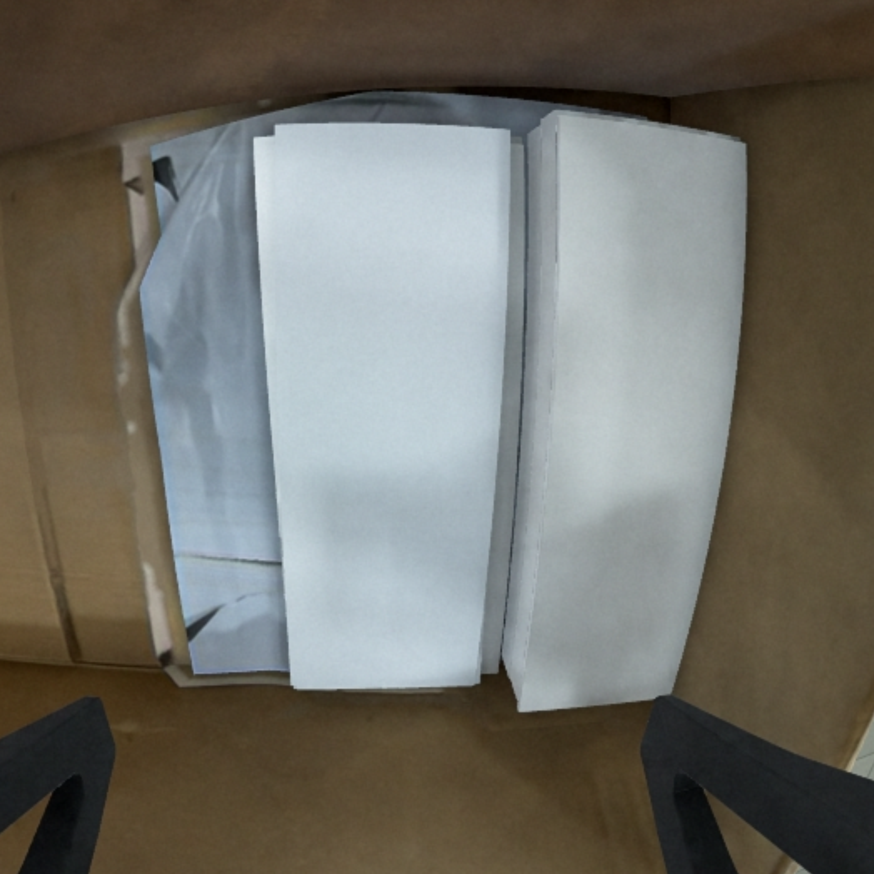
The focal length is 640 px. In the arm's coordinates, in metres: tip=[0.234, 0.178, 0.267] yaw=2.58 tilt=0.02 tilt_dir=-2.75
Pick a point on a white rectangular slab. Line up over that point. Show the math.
White rectangular slab: at (414, 205)
Going straight down, the gripper lands at: (371, 440)
Error right in the picture: about 0.018 m
Error up in the picture: about 0.099 m
Picture right, in the arm's axes = (cos(yaw), sin(yaw)) = (cos(2.58), sin(2.58)) = (-0.846, 0.533)
Picture up, in the arm's axes = (-sin(yaw), cos(yaw)) = (-0.533, -0.846)
Move = error right * picture right + error up * picture up = 0.018 * (-0.846, 0.533) + 0.099 * (-0.533, -0.846) = (-0.068, -0.074) m
Target = tip + move = (0.234, 0.178) + (-0.068, -0.074) = (0.166, 0.104) m
Distance to move = sqrt((-0.068)^2 + (-0.074)^2) = 0.100 m
Lined up to begin with (within 0.02 m)? 0.100 >= 0.02, so no
